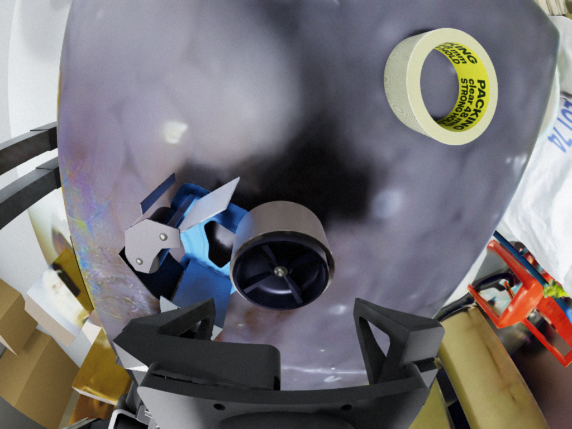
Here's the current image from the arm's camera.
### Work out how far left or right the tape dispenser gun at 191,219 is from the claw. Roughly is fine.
Left 7 centimetres

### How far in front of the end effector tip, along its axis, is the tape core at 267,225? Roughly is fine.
Around 3 centimetres

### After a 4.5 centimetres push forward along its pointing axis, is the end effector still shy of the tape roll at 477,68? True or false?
False

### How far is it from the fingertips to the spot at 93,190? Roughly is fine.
Around 26 centimetres

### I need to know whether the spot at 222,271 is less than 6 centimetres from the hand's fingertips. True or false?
False

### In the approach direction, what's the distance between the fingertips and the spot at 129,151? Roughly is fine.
Around 9 centimetres

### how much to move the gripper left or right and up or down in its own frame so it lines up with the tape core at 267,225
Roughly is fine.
Left 1 centimetre and up 5 centimetres

